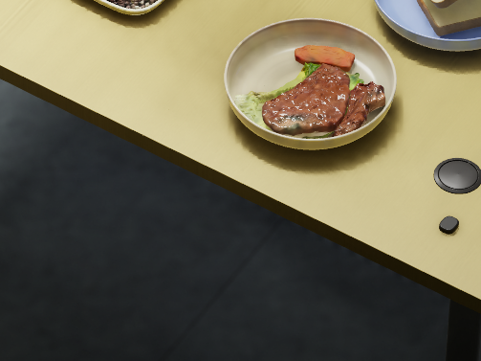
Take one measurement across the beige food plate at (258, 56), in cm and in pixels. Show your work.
True size ~ 20.7 cm
Edges: (224, 83), (396, 83)
Size in pixels = 396 - 224 = 172 px
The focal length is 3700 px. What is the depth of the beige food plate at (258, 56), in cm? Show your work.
Distance from the camera = focal length * true size / size in pixels = 3700 * 20.7 / 172 = 445.3 cm
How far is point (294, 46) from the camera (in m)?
4.519
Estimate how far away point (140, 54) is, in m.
4.522
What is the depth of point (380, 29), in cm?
454.8
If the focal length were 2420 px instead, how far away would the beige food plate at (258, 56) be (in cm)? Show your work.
Distance from the camera = focal length * true size / size in pixels = 2420 * 20.7 / 172 = 291.2 cm
